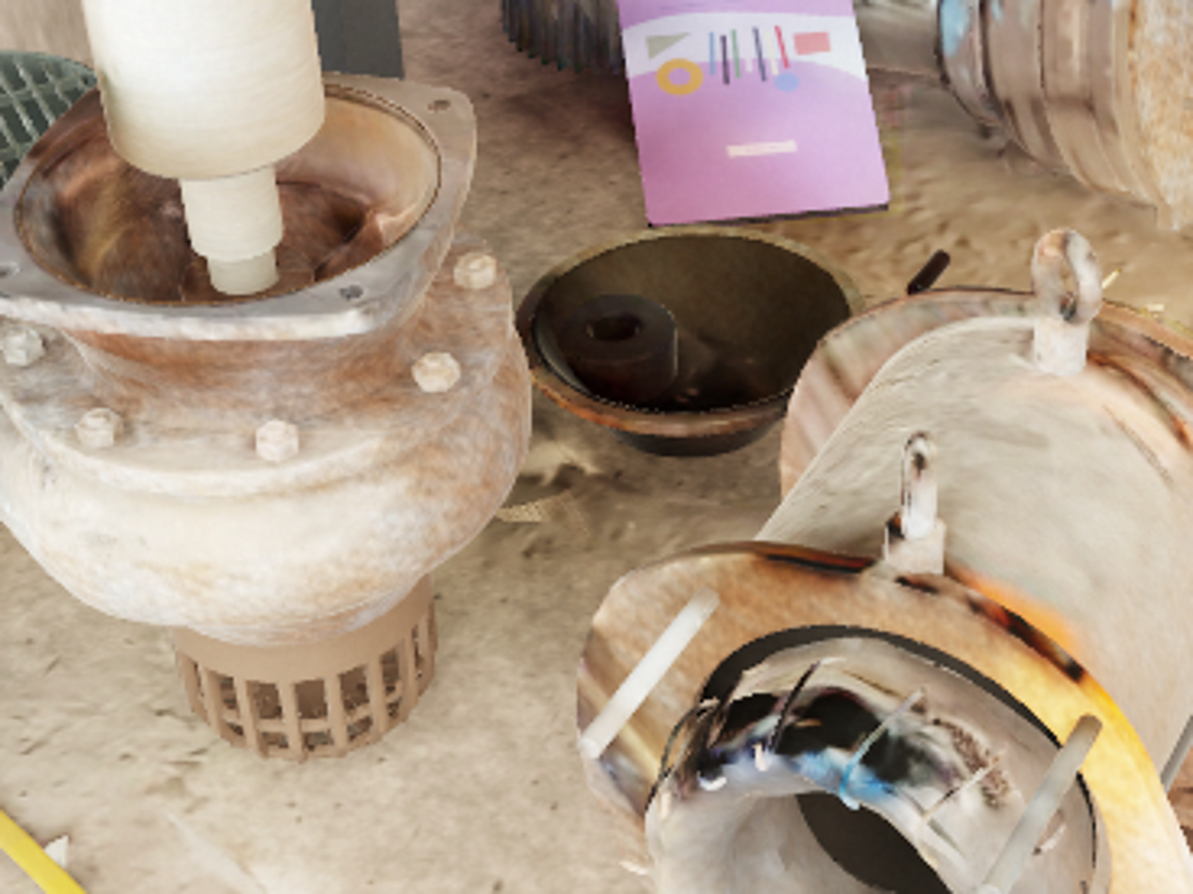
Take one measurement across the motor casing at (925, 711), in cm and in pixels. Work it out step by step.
Real span ≈ 25.2 cm
Edge pixels: (625, 575), (1179, 827)
Span in the image = √((1179 − 625)² + (827 − 575)²) = 609 px
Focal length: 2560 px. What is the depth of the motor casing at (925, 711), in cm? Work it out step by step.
Distance from the camera = focal length × real span ÷ span in the image = 2560 × 25.2 ÷ 609 = 105.9 cm
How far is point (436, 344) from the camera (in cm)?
125.9
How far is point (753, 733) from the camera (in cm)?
103.3
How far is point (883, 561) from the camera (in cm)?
103.7
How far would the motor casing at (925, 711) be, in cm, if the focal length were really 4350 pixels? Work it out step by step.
Distance from the camera = focal length × real span ÷ span in the image = 4350 × 25.2 ÷ 609 = 180.0 cm
